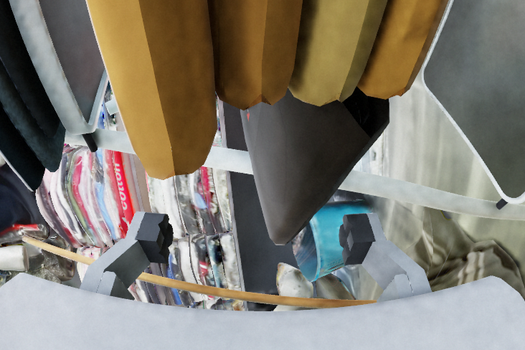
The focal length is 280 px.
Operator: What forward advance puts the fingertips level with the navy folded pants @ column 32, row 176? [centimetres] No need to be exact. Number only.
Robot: 9
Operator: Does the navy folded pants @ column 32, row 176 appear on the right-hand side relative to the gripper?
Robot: No.
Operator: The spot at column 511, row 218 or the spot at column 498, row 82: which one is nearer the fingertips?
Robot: spot at column 498, row 82
